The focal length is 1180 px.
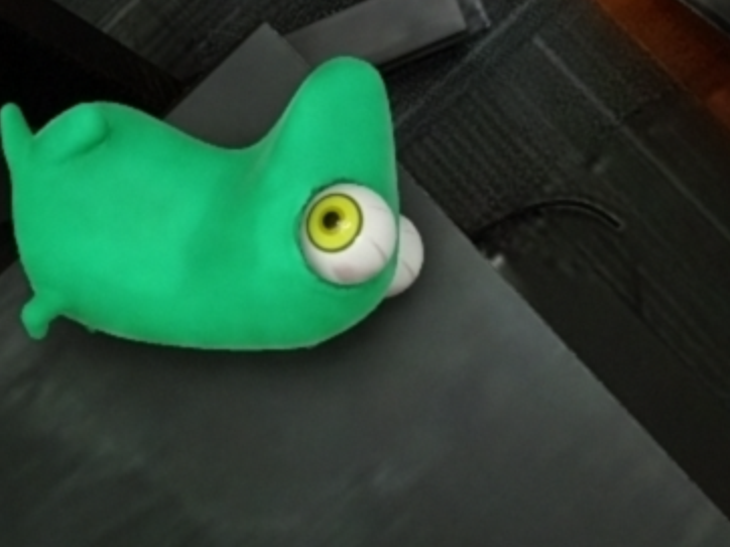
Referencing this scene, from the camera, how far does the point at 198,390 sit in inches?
15.27

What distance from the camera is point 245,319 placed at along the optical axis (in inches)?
13.10

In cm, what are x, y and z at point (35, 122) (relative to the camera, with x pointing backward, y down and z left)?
(-89.7, -11.7, 25.5)

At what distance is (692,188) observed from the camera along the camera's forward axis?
1079mm

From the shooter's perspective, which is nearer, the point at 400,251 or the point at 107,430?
the point at 400,251

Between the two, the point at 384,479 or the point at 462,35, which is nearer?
the point at 384,479

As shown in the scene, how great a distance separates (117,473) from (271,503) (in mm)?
53

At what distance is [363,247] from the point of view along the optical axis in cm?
31.4

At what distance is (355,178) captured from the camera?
0.326m

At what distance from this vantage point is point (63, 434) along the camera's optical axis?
39.6 centimetres

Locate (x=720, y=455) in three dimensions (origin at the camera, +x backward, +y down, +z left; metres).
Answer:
(-1.063, 0.161, -0.316)

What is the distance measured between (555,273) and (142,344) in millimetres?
750

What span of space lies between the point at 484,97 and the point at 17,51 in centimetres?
49.6

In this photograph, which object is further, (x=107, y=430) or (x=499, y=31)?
(x=499, y=31)

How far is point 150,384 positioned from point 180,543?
5.3 centimetres

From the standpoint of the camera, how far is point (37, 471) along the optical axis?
397 millimetres

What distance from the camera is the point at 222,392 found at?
386mm
